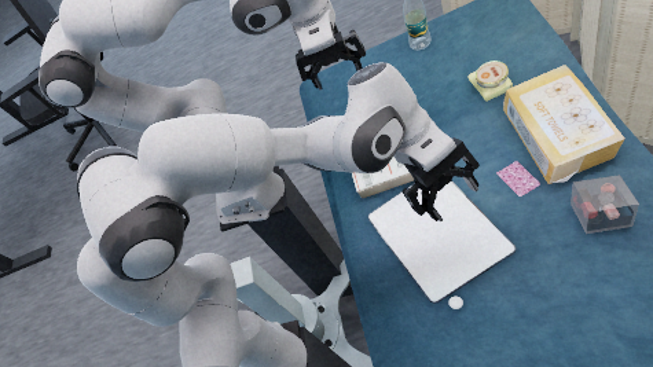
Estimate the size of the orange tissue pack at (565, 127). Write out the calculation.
Physical size ≈ 25.3 cm
Opposite edges: (535, 77), (590, 167)
Size in pixels = √((590 - 535)² + (167 - 77)²) = 105 px
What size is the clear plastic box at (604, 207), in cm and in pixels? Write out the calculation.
Physical size ≈ 11.0 cm
Opposite edges: (600, 177), (608, 229)
Size in pixels = √((608 - 600)² + (229 - 177)²) = 53 px
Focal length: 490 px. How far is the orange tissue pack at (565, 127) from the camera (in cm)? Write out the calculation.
Depth = focal length · physical size / size in pixels = 490 · 25.3 / 105 = 118.1 cm
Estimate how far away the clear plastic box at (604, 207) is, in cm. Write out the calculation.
Depth = focal length · physical size / size in pixels = 490 · 11.0 / 53 = 101.7 cm
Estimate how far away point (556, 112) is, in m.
1.115
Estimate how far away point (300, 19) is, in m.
0.940
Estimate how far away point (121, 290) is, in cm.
70.1
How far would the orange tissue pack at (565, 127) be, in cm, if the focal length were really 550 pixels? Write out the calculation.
Depth = focal length · physical size / size in pixels = 550 · 25.3 / 105 = 132.5 cm
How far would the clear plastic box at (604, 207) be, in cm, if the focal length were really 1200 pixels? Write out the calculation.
Depth = focal length · physical size / size in pixels = 1200 · 11.0 / 53 = 249.1 cm
